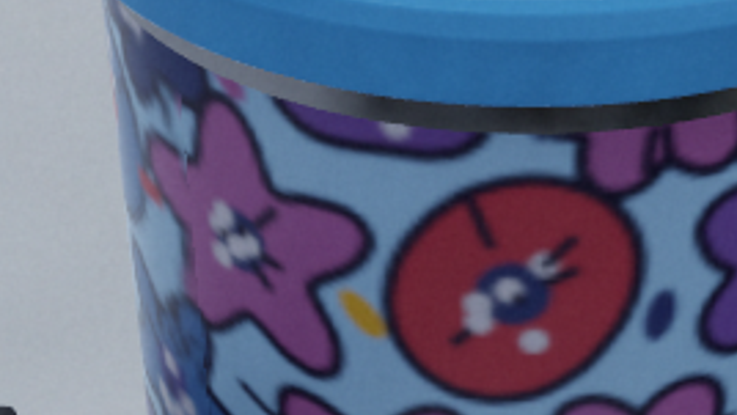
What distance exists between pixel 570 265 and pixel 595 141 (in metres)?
0.011

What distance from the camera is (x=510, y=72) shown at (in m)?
0.119

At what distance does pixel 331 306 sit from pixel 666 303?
0.026m

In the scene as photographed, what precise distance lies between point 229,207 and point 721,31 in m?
0.042

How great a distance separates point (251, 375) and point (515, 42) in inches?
1.72

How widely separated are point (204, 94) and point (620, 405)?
0.040 m

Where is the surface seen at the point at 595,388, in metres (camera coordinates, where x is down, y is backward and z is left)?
(0.014, -0.138, -0.017)

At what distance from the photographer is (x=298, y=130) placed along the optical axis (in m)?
0.131

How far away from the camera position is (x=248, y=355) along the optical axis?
14.7cm

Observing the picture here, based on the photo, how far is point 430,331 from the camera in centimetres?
13.6

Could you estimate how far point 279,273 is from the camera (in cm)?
14.0

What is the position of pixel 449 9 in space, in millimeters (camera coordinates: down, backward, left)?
(-13, -119, -5)

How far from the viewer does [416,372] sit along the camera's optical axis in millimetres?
139

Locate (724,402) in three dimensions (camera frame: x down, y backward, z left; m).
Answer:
(0.016, -0.142, -0.028)

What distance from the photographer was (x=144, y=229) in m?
0.155

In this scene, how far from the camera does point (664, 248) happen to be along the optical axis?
13.1cm

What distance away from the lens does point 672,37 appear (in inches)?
4.65
